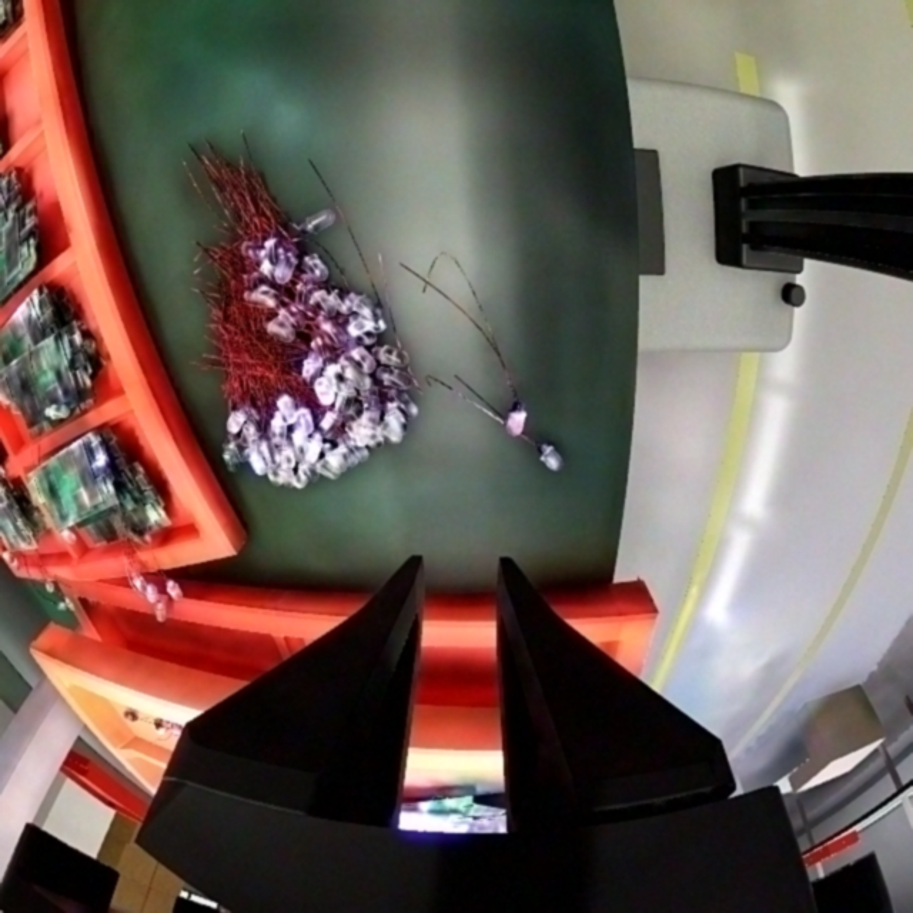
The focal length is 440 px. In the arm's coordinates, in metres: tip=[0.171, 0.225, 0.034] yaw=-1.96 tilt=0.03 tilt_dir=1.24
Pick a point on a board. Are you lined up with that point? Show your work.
Board: at (54, 482)
Spot straight below the gripper: (469, 443)
Offset right in the picture ≈ -0.224 m
Offset up in the picture ≈ -0.015 m
Picture right, in the arm's axes = (cos(yaw), sin(yaw)) = (cos(-1.96), sin(-1.96)) = (-0.379, -0.925)
Picture up, in the arm's axes = (-sin(yaw), cos(yaw)) = (0.925, -0.379)
Move = offset right × picture right + offset up × picture up = -0.224 × (-0.379, -0.925) + (-0.015) × (0.925, -0.379) = (0.071, 0.213) m
New position = tip + move = (0.171, 0.225) + (0.071, 0.213) = (0.242, 0.438) m
Distance to move = √(0.071² + 0.213²) = 0.225 m
Lined up (within 0.02 m)? 0.225 ≥ 0.02, so no
